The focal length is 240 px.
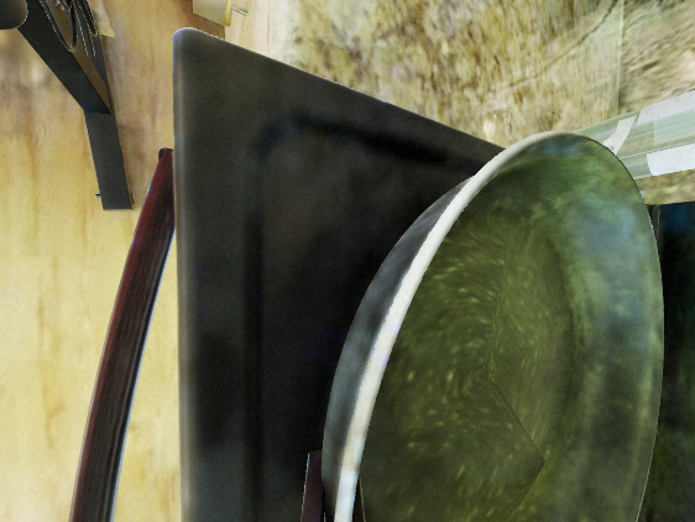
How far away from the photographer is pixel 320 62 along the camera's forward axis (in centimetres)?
16.3

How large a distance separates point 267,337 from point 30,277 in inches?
42.67

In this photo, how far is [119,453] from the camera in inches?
4.63

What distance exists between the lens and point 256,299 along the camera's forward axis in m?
0.09

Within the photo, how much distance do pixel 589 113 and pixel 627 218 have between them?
363 mm

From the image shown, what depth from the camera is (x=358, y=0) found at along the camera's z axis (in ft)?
0.58

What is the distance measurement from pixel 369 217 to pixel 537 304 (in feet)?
0.49

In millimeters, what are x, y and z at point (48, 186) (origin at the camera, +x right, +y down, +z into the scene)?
(-915, -225, 687)

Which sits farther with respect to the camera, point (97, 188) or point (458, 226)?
point (97, 188)

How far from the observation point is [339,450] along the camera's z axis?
2.68 inches

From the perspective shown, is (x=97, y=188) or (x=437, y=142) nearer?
(x=437, y=142)

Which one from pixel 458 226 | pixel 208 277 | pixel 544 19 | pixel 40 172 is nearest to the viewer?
pixel 208 277

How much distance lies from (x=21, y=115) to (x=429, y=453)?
1245 mm

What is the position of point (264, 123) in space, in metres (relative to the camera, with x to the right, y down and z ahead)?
(-0.032, -0.051, 0.091)

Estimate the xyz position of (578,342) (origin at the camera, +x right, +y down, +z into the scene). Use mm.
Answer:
(191, 69, 214)

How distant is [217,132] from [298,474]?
14.4 centimetres

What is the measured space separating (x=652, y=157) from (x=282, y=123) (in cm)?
39.1

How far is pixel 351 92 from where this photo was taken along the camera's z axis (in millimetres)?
110

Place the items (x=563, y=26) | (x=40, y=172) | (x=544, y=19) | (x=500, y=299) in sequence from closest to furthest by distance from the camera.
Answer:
(x=500, y=299) → (x=544, y=19) → (x=563, y=26) → (x=40, y=172)

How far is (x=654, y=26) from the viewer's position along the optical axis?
17.38 inches

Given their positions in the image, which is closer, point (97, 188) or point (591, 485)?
point (591, 485)

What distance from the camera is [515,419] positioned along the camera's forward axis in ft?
0.56

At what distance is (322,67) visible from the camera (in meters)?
0.16
